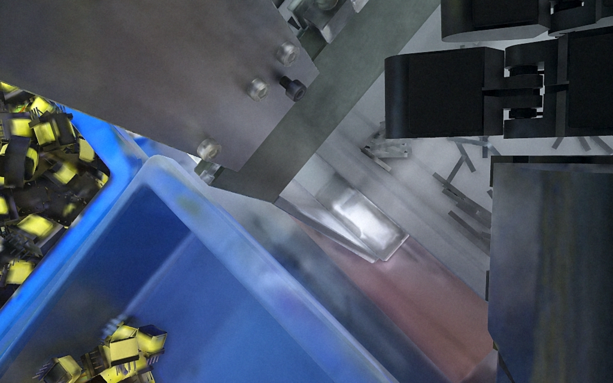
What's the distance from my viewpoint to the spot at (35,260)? The camera is 27.3 centimetres from the spot at (35,260).
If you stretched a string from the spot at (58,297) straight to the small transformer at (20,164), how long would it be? ~8.0 centimetres
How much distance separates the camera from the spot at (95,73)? I'd say 8.6 centimetres.
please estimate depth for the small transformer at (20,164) Estimated at 24.7 centimetres.
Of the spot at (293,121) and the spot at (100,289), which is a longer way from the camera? Farther: the spot at (100,289)
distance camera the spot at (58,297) Approximately 25.5 centimetres.
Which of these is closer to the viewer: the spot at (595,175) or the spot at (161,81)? Closer: the spot at (595,175)
